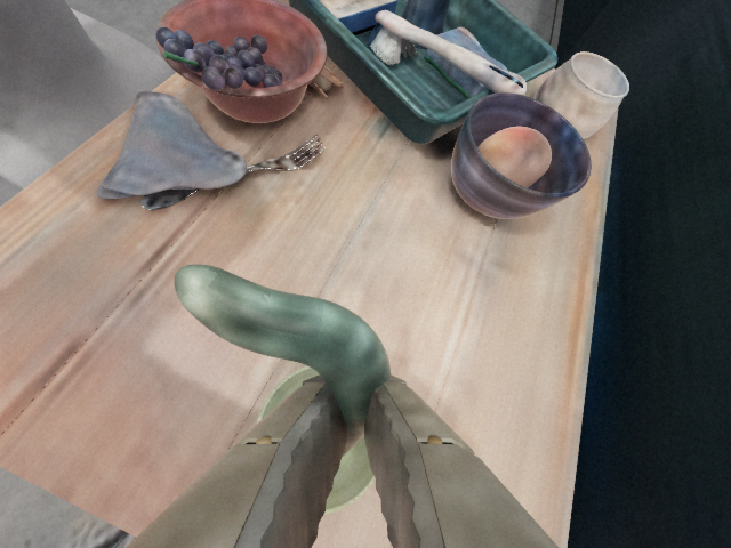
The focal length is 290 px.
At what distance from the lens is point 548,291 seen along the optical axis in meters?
0.343

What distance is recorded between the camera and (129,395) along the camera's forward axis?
23.3cm

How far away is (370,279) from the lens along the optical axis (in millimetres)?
308

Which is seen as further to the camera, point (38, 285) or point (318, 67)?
point (318, 67)

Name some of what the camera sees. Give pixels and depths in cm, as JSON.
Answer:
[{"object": "metal utensil", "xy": [275, 163], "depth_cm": 33.2}, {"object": "dark purple grapes", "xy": [230, 62], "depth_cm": 27.7}, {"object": "white brush", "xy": [401, 31], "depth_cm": 39.4}, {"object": "dark purple bowl", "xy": [484, 119], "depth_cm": 34.5}, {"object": "grey cloth", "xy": [165, 126], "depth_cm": 31.5}, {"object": "green curved vegetable", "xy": [326, 344], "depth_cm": 6.8}]

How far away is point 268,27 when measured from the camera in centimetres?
34.6

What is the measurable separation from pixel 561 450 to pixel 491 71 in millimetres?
414

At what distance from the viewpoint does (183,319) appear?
0.855 ft

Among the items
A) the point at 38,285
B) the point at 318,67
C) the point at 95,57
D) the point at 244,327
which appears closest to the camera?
the point at 244,327

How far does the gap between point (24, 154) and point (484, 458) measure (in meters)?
0.735

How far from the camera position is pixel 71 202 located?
281mm

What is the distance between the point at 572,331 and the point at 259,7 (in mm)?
513

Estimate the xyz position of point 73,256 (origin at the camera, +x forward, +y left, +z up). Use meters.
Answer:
(0.263, 0.264, 0.016)

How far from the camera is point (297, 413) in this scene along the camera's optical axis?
7.3 cm

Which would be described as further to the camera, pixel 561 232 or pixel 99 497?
pixel 561 232

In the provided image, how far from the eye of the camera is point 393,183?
1.185ft

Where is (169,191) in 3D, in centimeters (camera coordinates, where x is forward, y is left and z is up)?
(30.0, 20.2, 8.5)

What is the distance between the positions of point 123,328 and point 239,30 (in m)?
0.352
